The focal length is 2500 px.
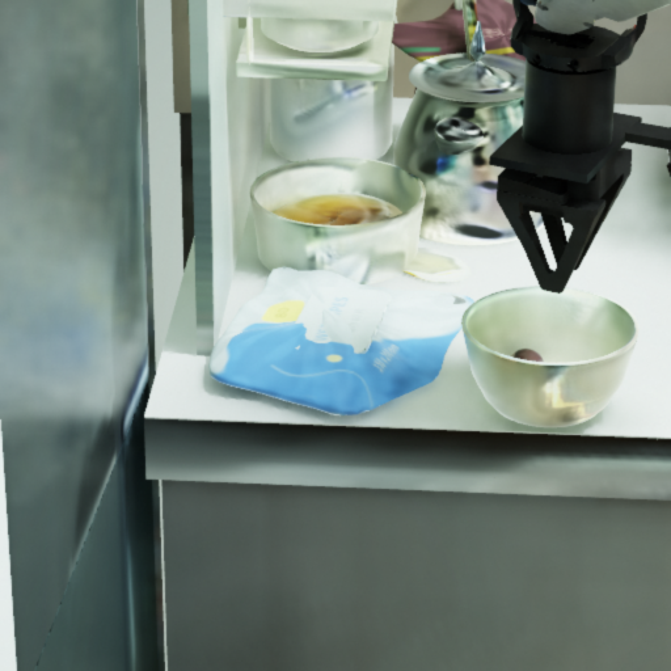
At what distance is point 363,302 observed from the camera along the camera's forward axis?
1.764 meters

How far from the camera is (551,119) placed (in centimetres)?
156.3

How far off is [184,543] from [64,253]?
1.130 ft

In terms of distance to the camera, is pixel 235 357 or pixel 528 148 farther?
pixel 235 357

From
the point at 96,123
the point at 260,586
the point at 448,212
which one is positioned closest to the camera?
the point at 96,123

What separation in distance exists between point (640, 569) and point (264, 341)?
11.92 inches

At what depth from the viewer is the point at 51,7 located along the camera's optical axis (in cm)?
138.6

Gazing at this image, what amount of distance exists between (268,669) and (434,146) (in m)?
0.413

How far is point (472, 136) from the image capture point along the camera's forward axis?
1.864 meters

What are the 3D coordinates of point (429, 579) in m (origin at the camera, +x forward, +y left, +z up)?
(1.739, -0.065, -0.170)

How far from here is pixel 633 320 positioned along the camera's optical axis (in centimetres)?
166.4

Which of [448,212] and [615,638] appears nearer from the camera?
[615,638]

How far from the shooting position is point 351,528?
1.724 metres

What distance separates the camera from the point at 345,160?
1933mm

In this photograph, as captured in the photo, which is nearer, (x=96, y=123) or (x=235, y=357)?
(x=96, y=123)

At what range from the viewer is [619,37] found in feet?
5.093

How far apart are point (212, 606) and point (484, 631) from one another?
191 mm

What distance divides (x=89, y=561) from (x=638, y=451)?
0.368 m

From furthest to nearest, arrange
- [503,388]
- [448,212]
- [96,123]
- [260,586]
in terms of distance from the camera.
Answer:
[448,212], [260,586], [503,388], [96,123]

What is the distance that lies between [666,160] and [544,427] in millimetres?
472

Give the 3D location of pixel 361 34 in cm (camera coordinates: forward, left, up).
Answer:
(175.1, -1.8, 21.0)

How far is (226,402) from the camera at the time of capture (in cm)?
168.5

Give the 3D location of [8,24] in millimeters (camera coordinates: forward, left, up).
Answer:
(1288, 168, 160)
